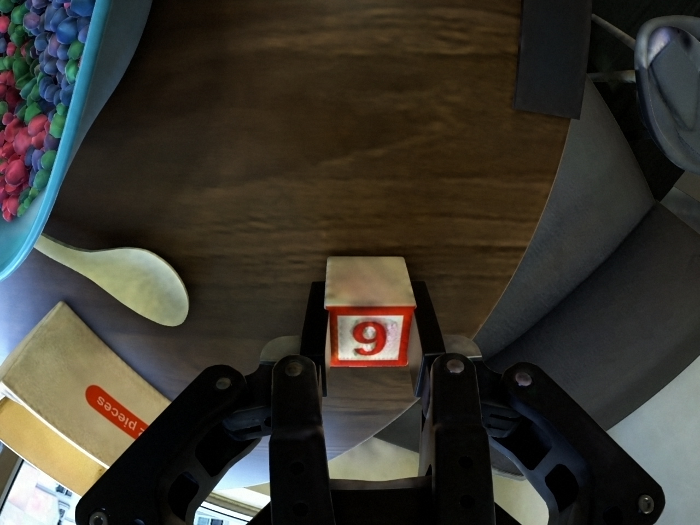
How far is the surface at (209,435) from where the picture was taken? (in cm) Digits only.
8.8
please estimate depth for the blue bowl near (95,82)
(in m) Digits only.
0.049
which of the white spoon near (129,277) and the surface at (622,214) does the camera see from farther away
surface at (622,214)
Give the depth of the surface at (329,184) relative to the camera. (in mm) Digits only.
122
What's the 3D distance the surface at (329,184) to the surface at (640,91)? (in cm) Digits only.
94.8
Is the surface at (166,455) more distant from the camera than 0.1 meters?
No
